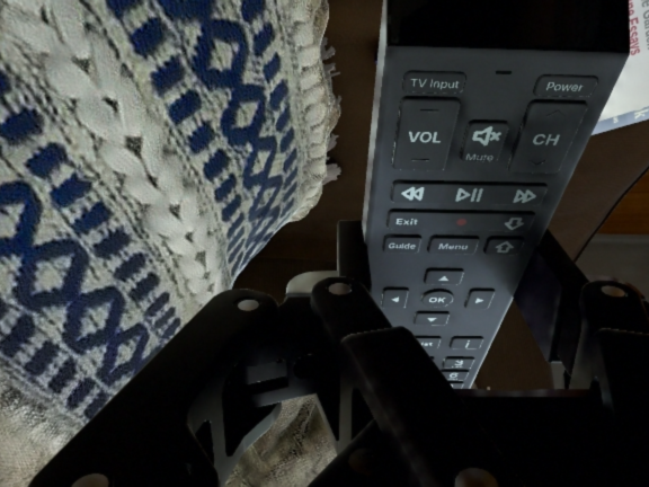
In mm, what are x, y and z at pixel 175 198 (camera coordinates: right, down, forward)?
(-83, -25, 338)

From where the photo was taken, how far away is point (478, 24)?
0.346 feet

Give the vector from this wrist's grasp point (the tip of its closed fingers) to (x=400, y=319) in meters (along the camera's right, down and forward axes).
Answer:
(-0.009, 0.020, 0.007)

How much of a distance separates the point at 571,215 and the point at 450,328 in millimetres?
520

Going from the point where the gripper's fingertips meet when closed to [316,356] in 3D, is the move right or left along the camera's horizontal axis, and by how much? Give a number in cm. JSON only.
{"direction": "left", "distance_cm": 3.4}

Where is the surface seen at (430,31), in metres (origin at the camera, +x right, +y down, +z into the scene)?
(0.019, -0.037, 0.105)

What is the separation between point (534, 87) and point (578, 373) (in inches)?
2.20

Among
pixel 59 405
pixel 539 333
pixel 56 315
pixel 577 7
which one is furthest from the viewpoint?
pixel 59 405

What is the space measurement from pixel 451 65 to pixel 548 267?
58 mm

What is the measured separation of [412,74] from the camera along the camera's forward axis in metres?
0.109

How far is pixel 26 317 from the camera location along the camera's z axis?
30.9 centimetres

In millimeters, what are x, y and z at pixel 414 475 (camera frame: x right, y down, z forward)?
(11, 30, 76)

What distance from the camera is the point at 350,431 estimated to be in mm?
104

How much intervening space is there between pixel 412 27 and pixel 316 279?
0.194ft

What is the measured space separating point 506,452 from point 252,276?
74.2 cm

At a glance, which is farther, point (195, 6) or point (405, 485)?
point (195, 6)

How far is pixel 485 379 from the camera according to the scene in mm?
751

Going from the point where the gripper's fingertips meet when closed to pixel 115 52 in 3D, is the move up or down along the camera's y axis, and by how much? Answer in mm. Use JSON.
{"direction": "up", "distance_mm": 90}

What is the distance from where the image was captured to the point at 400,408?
84mm

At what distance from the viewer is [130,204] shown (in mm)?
325

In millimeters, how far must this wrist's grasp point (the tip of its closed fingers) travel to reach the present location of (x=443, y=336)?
31

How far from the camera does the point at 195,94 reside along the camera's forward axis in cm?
32.2

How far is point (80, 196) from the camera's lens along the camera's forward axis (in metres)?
0.304

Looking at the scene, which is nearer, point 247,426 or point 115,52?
point 247,426

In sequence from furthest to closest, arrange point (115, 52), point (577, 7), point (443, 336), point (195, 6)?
1. point (195, 6)
2. point (115, 52)
3. point (443, 336)
4. point (577, 7)

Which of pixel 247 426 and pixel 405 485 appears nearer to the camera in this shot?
pixel 405 485
